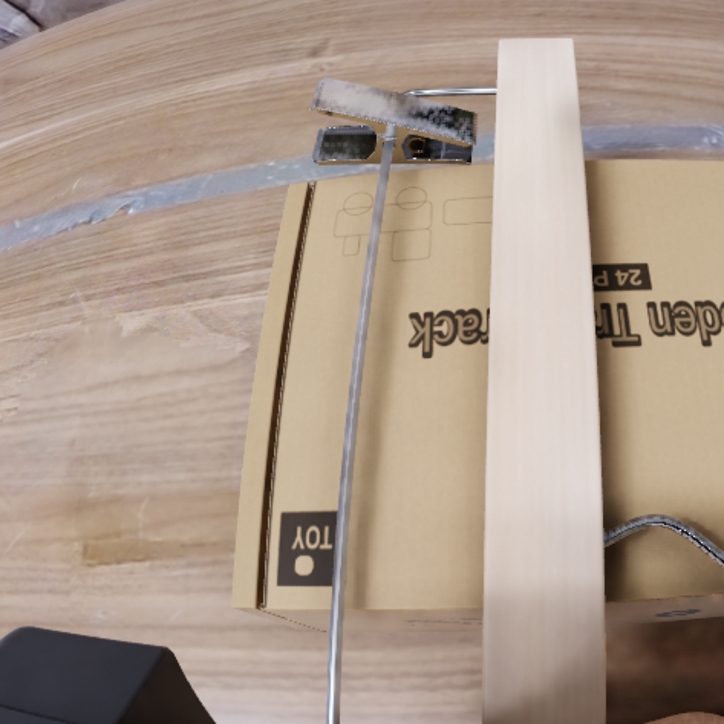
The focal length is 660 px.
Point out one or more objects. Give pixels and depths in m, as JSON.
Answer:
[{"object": "long wooden beam", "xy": [560, 392], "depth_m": 0.155}]

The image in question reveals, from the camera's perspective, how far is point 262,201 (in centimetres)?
32.3

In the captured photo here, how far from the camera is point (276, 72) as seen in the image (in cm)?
37.9

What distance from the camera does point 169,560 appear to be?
24.5cm

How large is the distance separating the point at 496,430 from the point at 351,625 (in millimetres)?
81

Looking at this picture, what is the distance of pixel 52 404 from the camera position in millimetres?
298

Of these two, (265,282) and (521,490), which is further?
(265,282)

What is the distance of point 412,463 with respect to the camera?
172 mm

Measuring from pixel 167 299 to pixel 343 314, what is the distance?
140mm

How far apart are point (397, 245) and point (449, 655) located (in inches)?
5.29

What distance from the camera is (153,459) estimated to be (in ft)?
0.879

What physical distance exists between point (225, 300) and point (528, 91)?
0.160m

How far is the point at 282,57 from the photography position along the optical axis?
0.386 metres

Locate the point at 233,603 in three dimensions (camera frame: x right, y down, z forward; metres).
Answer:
(-0.036, 0.062, 0.166)

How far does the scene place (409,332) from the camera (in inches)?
7.53

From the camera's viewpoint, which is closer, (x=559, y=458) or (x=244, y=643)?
(x=559, y=458)

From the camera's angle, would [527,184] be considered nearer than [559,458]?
No

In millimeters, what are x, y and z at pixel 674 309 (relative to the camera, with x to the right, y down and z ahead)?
(88, -16, 174)
